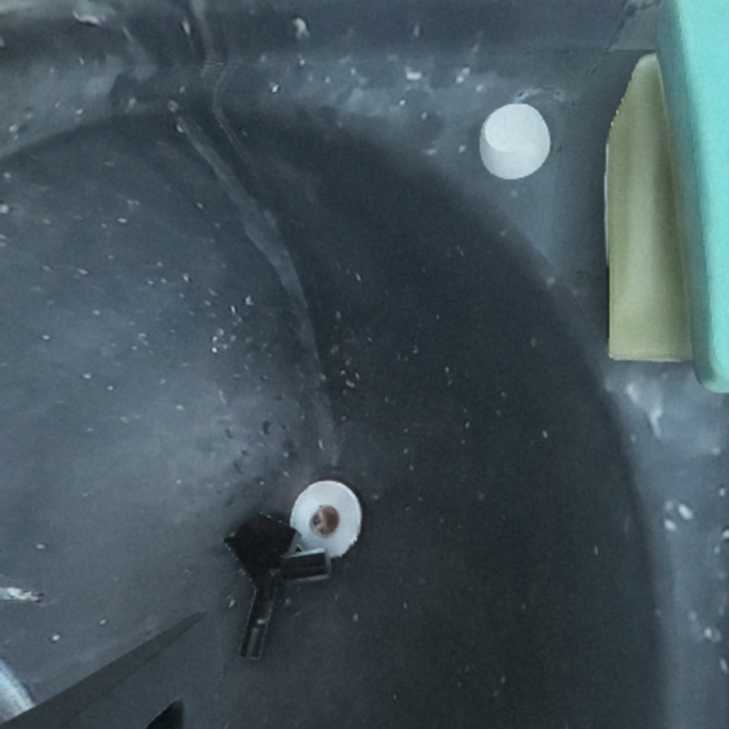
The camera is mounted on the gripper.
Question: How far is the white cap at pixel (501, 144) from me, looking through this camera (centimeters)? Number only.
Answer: 20.0

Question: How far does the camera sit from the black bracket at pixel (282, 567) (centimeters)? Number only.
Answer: 40.2

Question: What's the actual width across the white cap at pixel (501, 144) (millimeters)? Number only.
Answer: 25

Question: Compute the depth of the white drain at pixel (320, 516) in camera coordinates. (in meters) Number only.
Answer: 0.443

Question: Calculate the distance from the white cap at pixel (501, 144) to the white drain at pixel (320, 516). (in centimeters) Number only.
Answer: 32.9

